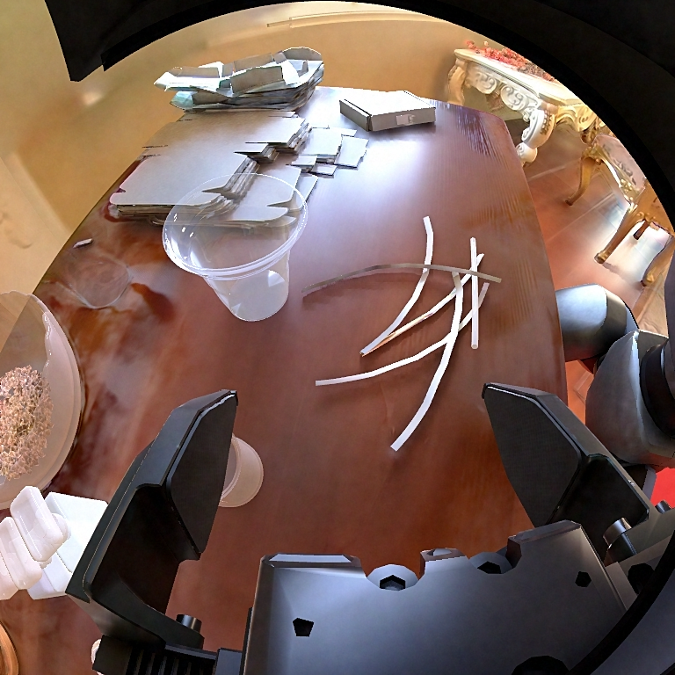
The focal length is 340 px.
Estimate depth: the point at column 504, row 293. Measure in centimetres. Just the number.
29.1
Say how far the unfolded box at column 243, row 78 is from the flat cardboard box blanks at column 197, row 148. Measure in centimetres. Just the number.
13.1
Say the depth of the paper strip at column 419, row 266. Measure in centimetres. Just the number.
29.6
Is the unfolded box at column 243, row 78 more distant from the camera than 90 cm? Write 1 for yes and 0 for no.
0
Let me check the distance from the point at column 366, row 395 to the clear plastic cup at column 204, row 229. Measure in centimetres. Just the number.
17.5
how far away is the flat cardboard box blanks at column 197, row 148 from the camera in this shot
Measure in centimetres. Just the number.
36.8
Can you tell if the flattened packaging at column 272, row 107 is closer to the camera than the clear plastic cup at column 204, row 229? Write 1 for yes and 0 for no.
0
